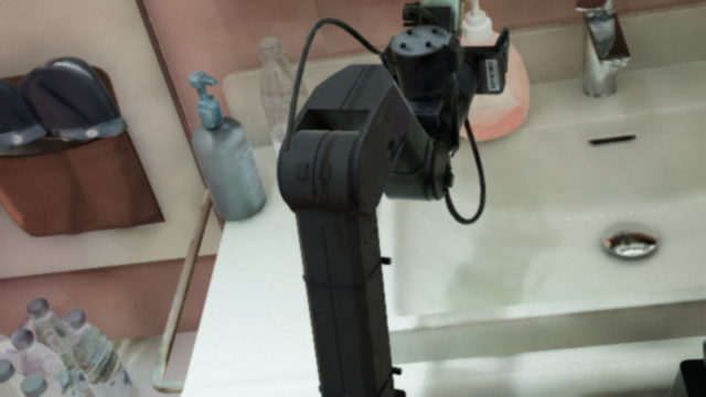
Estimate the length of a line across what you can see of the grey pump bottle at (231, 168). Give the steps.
True size ≈ 7.2 cm
Endpoints: (204, 179), (255, 159)
Size in the image = √((255 - 204)² + (179 - 159)²) = 55 px
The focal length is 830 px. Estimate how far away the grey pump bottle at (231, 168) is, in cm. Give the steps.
Depth = focal length · true size / size in the image = 830 · 7.2 / 55 = 108.7 cm
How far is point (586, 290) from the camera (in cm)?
98.6
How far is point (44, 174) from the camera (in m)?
1.280
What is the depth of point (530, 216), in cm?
109.6
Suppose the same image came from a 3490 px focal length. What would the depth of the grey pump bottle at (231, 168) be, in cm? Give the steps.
Depth = focal length · true size / size in the image = 3490 · 7.2 / 55 = 456.9 cm
